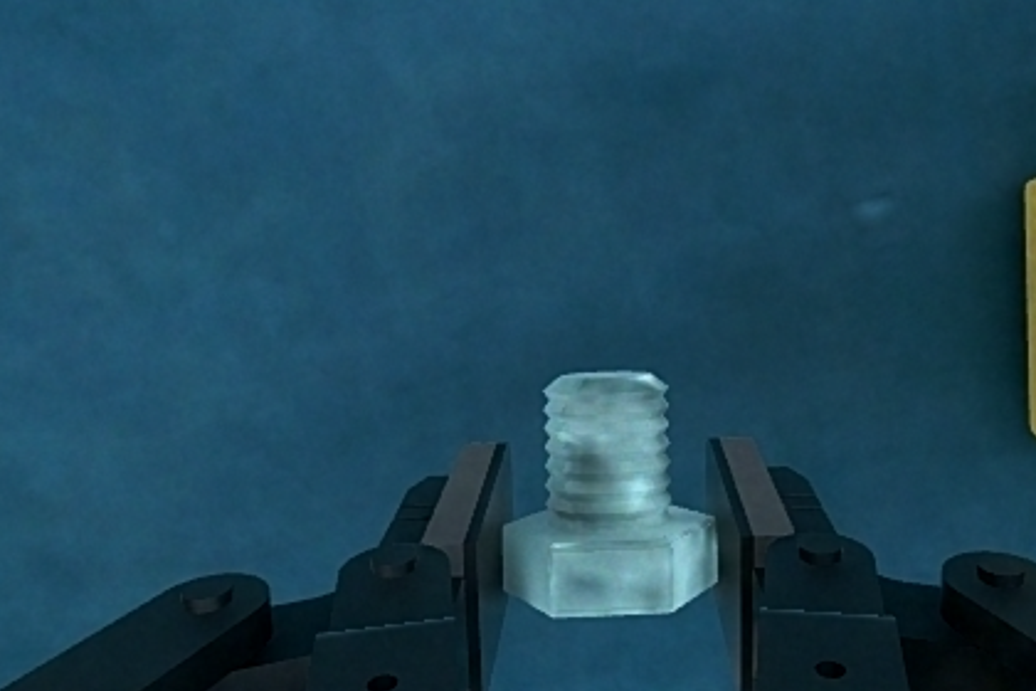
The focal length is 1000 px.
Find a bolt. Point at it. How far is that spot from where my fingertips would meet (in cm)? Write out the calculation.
Where the fingertips would meet: pixel (609, 517), depth ≈ 15.0 cm
Bolt: pixel (603, 494), depth ≈ 13.6 cm
Ahead = object depth - fingertip depth = 13.6 - 15.0 = -1.4 cm
Right of the fingertips ≈ 0.0 cm
Down from the fingertips ≈ -0.7 cm
Total distance = √(ahead² + right² + down²) = √((-1.4)² + 0.0² + (-0.7)²) = 1.6 cm
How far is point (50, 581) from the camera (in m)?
0.245
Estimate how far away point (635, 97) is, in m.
0.236
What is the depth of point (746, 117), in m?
0.239
